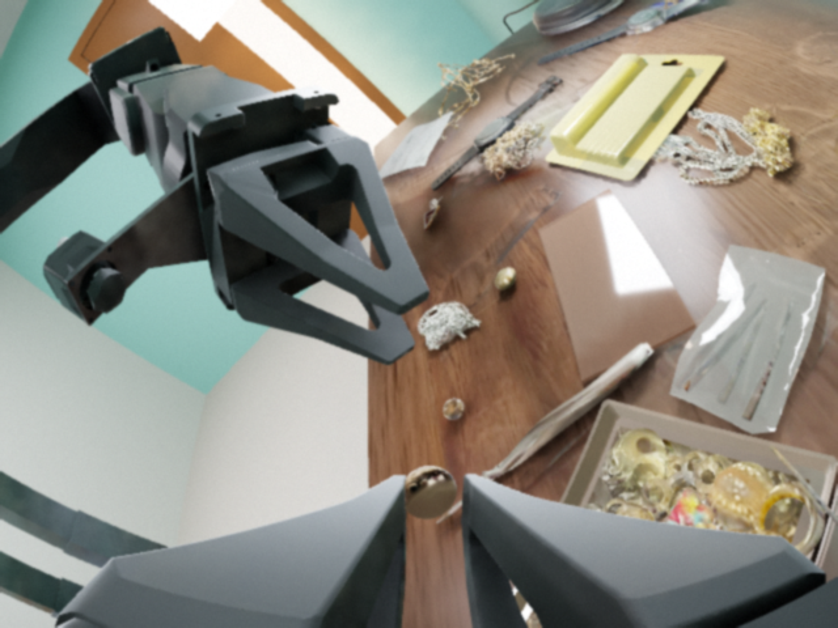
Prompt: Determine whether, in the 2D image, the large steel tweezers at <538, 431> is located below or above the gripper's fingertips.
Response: Above.

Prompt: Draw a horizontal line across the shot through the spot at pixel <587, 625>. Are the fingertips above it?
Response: Yes.

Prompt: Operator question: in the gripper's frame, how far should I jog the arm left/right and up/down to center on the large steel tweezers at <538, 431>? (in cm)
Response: 4.6 cm right / 1.4 cm down.

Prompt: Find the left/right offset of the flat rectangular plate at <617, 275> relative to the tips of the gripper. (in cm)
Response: 9.2 cm right.

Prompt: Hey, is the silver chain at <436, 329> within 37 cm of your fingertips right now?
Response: Yes.

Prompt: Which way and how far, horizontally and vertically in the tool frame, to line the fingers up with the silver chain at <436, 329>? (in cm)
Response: 0.7 cm right / 1.3 cm up.

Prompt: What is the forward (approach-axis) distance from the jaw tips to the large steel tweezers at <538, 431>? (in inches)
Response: 2.8 in.

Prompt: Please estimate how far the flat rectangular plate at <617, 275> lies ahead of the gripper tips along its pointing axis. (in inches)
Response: 4.0 in.

